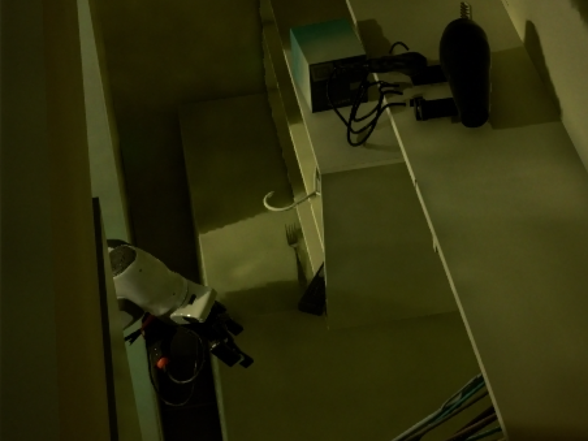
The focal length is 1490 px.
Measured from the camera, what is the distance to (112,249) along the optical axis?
2737 millimetres

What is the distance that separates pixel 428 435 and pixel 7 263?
63.39 inches

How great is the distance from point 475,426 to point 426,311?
0.65m

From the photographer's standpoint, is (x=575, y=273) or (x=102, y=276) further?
(x=575, y=273)

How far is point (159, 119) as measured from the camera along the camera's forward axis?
3.51 meters

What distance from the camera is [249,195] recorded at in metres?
3.21

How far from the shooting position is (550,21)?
254.3cm

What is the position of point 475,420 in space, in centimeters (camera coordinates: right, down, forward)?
(27.5, 30.3, 225.9)

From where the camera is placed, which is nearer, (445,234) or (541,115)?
(445,234)

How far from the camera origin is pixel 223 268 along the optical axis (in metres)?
3.02

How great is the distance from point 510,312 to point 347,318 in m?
0.69

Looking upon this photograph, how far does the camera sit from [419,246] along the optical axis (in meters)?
2.77

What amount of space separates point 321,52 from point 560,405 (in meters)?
0.93

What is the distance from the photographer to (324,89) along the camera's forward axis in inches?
107.86

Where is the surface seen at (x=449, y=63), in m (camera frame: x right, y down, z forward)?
(0.270, -0.273, 2.590)

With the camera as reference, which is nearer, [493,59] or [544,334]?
[544,334]

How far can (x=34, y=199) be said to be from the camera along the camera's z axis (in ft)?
6.17

